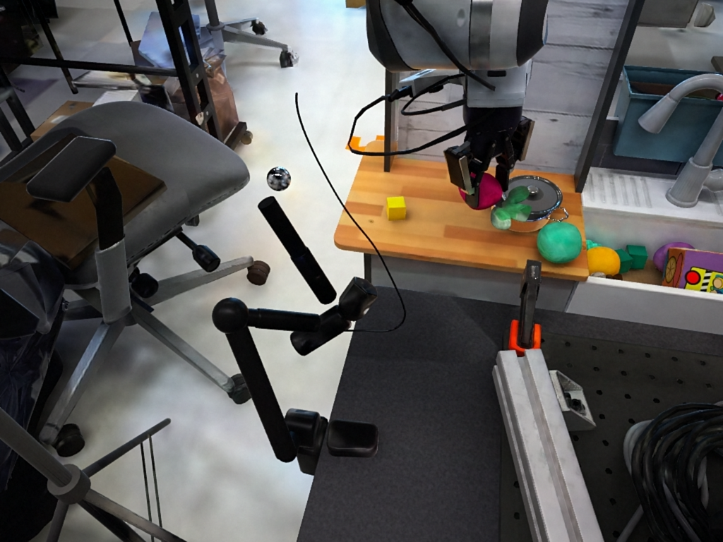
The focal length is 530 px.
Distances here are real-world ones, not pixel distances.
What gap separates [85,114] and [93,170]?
2.043 feet

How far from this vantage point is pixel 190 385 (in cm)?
134.5

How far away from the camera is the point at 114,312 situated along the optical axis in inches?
37.05

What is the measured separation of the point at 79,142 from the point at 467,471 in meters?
0.708

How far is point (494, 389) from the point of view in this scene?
1.700ft

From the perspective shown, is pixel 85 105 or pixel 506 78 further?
pixel 85 105

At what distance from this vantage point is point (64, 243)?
0.945 metres

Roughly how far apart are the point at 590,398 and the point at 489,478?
0.125 metres

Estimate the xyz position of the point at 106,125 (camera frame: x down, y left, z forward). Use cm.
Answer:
(-33.6, 58.9, 123.0)

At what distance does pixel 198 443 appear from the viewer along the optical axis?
124.0cm

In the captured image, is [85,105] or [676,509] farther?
[85,105]

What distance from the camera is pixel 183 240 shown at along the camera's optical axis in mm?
1137

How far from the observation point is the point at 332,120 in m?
2.162

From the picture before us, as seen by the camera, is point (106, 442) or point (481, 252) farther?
point (106, 442)

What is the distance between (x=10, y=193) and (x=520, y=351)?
1.008 m

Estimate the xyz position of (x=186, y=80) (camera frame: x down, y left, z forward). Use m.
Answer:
(-0.564, 0.516, 1.568)

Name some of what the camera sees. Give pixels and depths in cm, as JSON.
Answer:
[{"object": "green plush toy", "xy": [558, 242], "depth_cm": 77.2}, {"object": "faucet", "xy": [714, 82], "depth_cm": 75.2}]

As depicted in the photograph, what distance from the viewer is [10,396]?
90.0 cm
